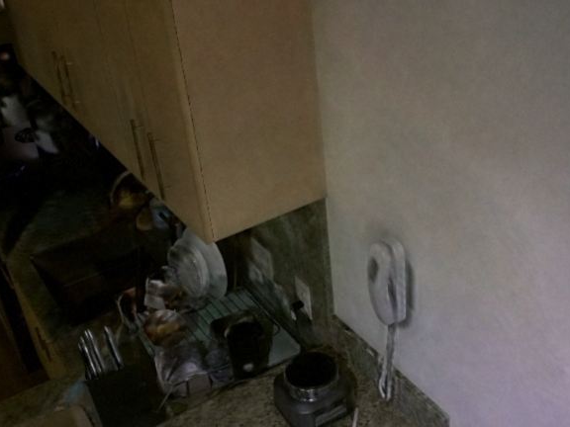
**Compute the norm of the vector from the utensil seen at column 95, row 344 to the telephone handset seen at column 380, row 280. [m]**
About 0.75 m.

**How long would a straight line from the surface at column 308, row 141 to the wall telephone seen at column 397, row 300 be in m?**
About 0.41 m.

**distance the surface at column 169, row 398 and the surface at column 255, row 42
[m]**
About 1.02 m.

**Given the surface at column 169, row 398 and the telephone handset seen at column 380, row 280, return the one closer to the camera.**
The telephone handset seen at column 380, row 280.

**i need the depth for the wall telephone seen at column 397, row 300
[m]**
About 1.72 m.

